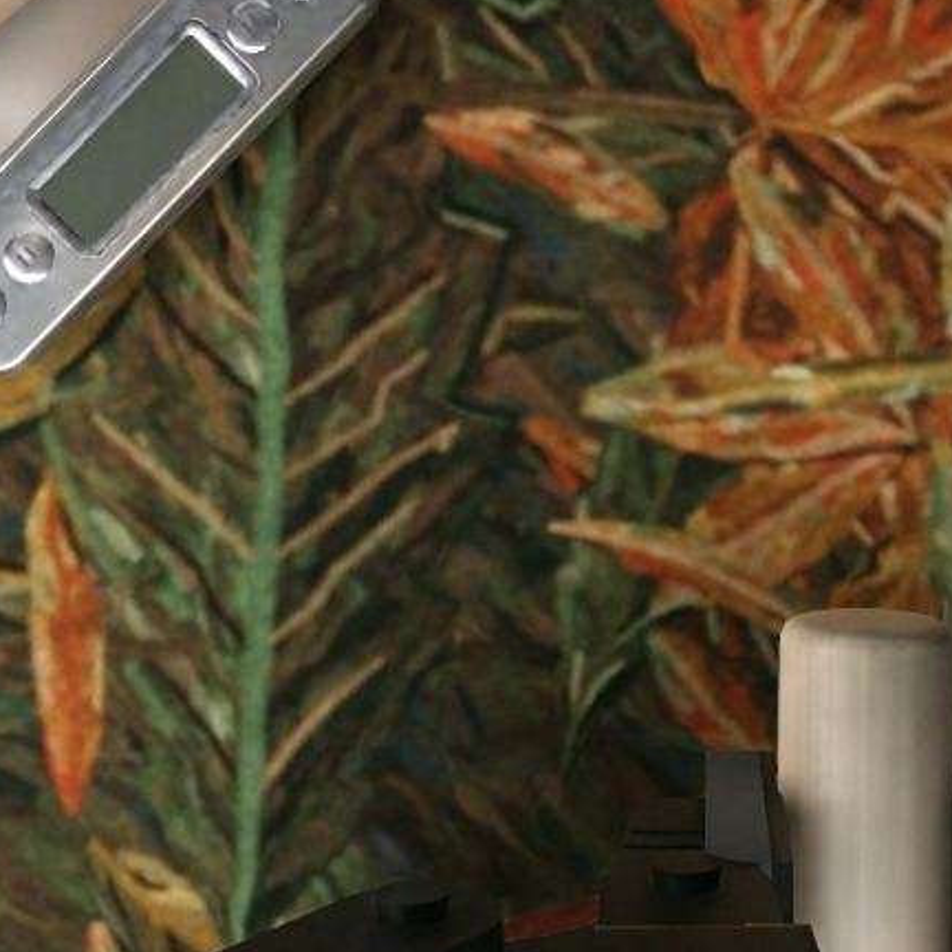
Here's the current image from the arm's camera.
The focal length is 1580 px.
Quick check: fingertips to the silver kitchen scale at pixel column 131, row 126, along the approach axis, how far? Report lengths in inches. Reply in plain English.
The fingertips would draw level with the silver kitchen scale at pixel column 131, row 126 after a forward move of 5.8 in.
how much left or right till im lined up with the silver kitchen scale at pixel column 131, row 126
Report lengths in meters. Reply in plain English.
The horizontal offset in the image from the tool tip to the silver kitchen scale at pixel column 131, row 126 is 0.117 m left.
